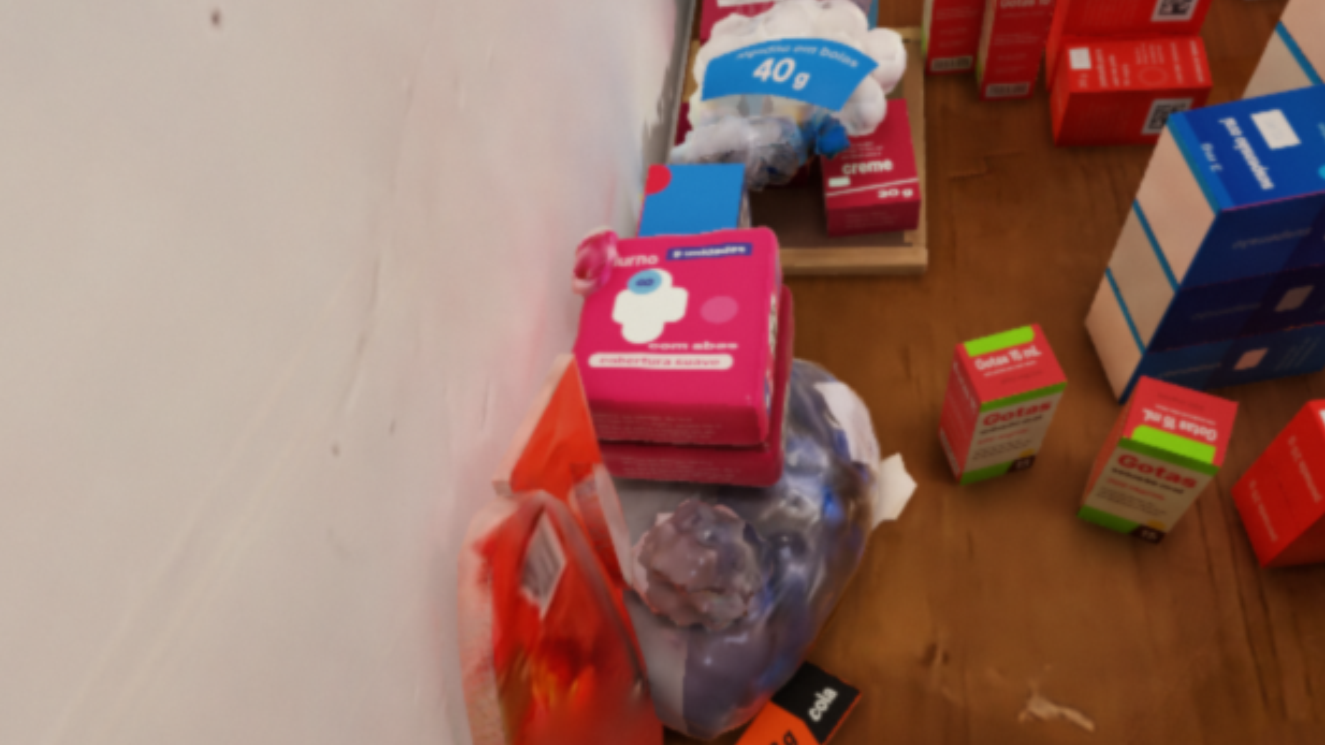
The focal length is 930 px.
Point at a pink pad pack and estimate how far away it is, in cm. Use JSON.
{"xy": [709, 295], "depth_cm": 38.5}
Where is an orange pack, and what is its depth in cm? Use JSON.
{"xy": [544, 608], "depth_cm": 32.6}
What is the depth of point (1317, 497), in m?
0.393
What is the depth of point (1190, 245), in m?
0.395
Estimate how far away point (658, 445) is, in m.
0.400
